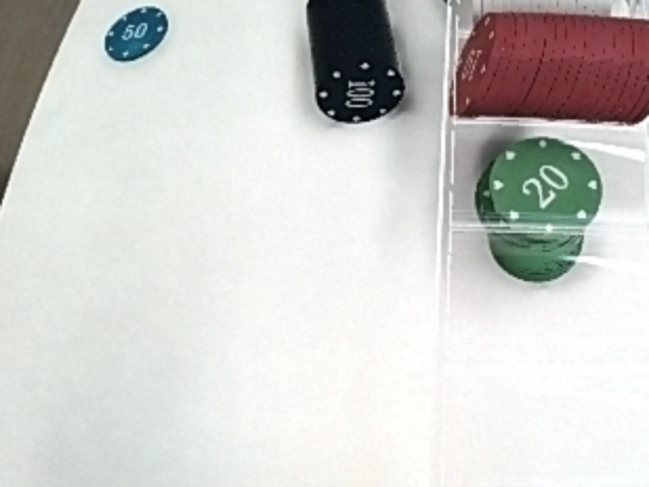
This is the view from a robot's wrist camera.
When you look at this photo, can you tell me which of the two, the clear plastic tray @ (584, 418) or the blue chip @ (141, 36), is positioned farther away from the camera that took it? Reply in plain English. Between the blue chip @ (141, 36) and the clear plastic tray @ (584, 418), the one that lies farther from the camera is the blue chip.
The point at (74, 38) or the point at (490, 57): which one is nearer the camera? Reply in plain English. In the comparison between the point at (74, 38) and the point at (490, 57), the closer to the camera is the point at (490, 57).
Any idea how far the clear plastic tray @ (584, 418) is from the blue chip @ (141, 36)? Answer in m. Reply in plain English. The blue chip @ (141, 36) lies at a distance from the clear plastic tray @ (584, 418) of about 0.295 metres.
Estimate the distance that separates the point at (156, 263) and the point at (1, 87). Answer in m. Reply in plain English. The real-world distance between the point at (156, 263) and the point at (1, 87) is approximately 1.446 metres.
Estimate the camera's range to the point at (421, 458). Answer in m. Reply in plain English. Along the camera's viewing axis, the point at (421, 458) is 0.224 metres out.
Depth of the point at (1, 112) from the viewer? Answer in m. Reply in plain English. The estimated depth of the point at (1, 112) from the camera is 1.411 metres.
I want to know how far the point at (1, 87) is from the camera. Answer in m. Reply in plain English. Seen from the camera, the point at (1, 87) lies at a depth of 1.450 metres.
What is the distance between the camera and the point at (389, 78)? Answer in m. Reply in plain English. Measured from the camera, the point at (389, 78) is 0.265 metres away.
